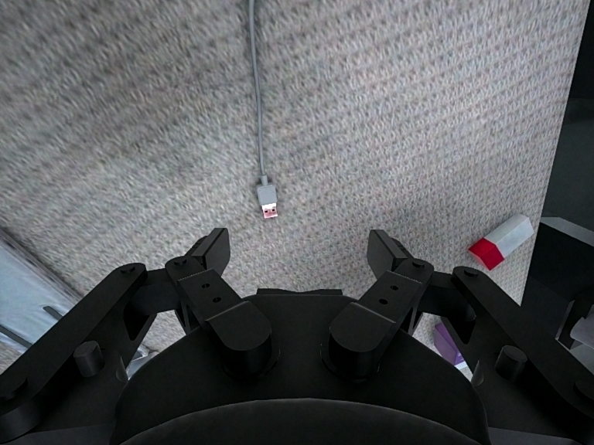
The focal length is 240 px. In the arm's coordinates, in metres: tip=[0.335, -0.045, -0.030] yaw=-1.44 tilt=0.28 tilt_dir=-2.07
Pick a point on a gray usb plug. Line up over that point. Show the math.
Gray usb plug: pixel (269, 203)
Going straight down, the gripper lands at: (282, 199)
Error right in the picture ≈ -0.012 m
Error up in the picture ≈ 0.001 m
Picture right, in the arm's axes = (cos(yaw), sin(yaw)) = (cos(-1.44), sin(-1.44)) = (0.130, -0.991)
Picture up, in the arm's axes = (-sin(yaw), cos(yaw)) = (0.991, 0.130)
Move = error right × picture right + error up × picture up = -0.012 × (0.130, -0.991) + 0.001 × (0.991, 0.130) = (-0.001, 0.012) m
New position = tip + move = (0.335, -0.045) + (-0.001, 0.012) = (0.334, -0.033) m
Length of the move = √((-0.001)² + 0.012²) = 0.012 m
Lined up already (within 0.02 m)? 0.012 < 0.02, so yes
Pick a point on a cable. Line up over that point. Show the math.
Cable: pixel (261, 157)
Going straight down, the gripper lands at: (282, 199)
Error right in the picture ≈ -0.015 m
Error up in the picture ≈ 0.037 m
Picture right, in the arm's axes = (cos(yaw), sin(yaw)) = (cos(-1.44), sin(-1.44)) = (0.130, -0.991)
Picture up, in the arm's axes = (-sin(yaw), cos(yaw)) = (0.991, 0.130)
Move = error right × picture right + error up × picture up = -0.015 × (0.130, -0.991) + 0.037 × (0.991, 0.130) = (0.035, 0.020) m
New position = tip + move = (0.335, -0.045) + (0.035, 0.020) = (0.370, -0.025) m
Length of the move = √(0.035² + 0.020²) = 0.040 m
Lined up already (within 0.02 m)? 0.040 ≥ 0.02, so no
